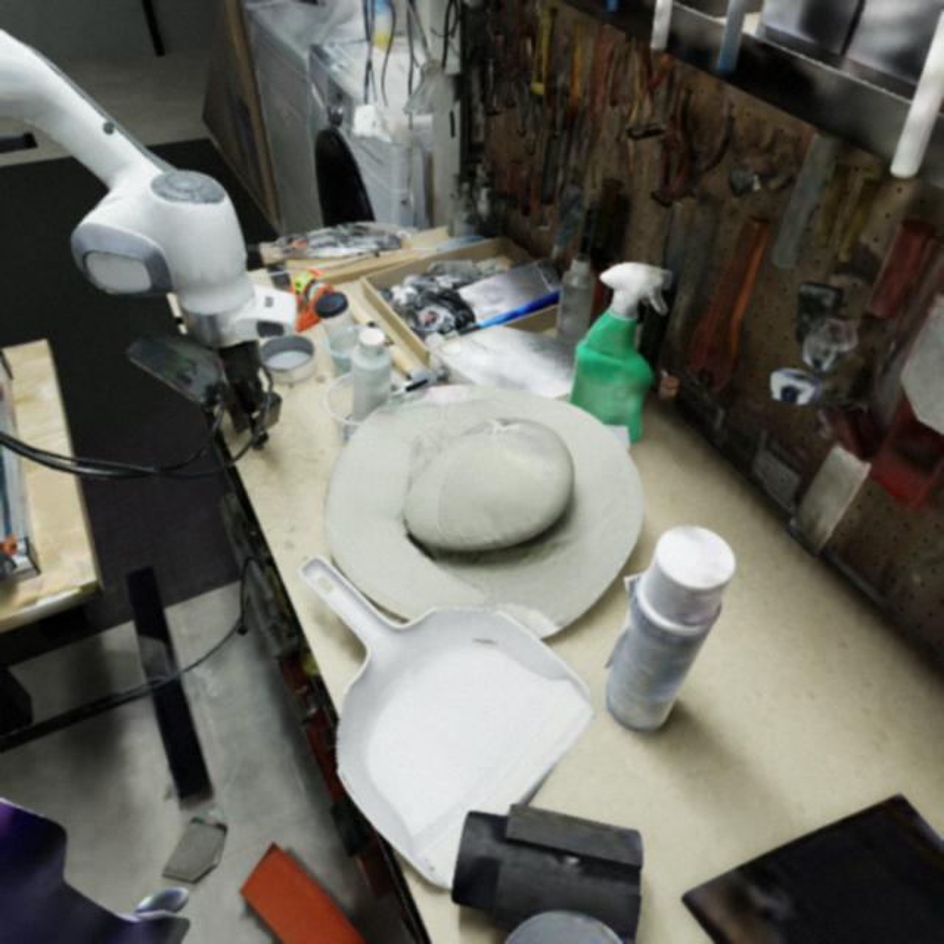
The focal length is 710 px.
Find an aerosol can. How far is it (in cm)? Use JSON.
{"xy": [655, 686], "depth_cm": 65.7}
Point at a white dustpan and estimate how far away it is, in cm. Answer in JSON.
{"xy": [481, 702], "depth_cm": 75.0}
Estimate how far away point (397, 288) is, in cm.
120.2
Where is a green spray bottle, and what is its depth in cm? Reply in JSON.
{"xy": [623, 376], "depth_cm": 94.0}
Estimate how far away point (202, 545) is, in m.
2.037
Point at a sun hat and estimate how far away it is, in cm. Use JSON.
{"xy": [419, 493], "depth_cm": 83.7}
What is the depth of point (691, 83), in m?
0.847
